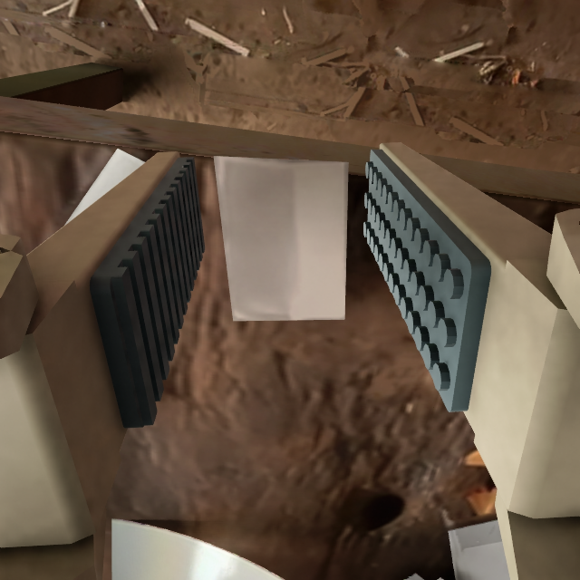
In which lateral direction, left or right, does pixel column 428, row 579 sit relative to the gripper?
I'd say right.

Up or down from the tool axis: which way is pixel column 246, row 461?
In the gripper's own frame, pointing straight at pixel column 246, row 461 requires the gripper to move down.

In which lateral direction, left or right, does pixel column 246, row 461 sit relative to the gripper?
I'd say left.

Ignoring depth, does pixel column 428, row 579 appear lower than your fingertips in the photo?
Yes.

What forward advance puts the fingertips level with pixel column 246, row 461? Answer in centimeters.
1.4 centimetres forward.

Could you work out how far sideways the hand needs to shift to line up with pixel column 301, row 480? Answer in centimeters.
From here, 0.6 centimetres to the right.

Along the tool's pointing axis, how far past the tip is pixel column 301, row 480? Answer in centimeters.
Approximately 1.4 centimetres.

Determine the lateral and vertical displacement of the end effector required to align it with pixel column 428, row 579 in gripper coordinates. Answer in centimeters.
The gripper should go 5.3 centimetres to the right and 14.7 centimetres down.

